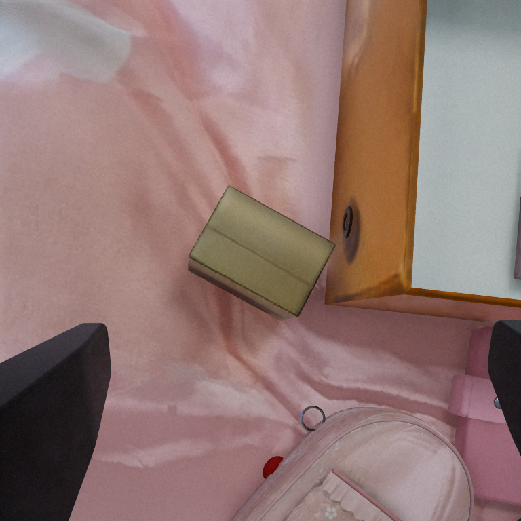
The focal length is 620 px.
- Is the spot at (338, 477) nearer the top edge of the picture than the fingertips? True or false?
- False.
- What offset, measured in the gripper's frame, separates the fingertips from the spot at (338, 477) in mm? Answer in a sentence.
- Travel 30 millimetres right, 139 millimetres down and 134 millimetres forward.
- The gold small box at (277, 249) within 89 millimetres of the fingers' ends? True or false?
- False
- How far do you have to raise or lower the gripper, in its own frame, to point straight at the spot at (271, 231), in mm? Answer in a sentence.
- For the arm to point straight at the spot at (271, 231), its up/down shift in the tool frame is 36 millimetres down.
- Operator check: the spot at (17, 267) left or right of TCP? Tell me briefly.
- Left for the spot at (17, 267).
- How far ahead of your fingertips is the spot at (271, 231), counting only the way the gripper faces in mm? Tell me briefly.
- Close to 180 millimetres.
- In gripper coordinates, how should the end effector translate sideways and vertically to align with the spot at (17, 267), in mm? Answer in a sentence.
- The alignment correction needed for the spot at (17, 267) in the gripper frame is 121 millimetres left and 54 millimetres down.
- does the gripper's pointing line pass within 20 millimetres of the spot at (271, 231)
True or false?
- False
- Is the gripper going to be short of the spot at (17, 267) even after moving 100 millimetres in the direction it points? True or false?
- True
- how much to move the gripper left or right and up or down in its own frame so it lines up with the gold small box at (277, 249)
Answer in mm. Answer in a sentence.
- The alignment correction needed for the gold small box at (277, 249) in the tool frame is 3 millimetres right and 43 millimetres down.
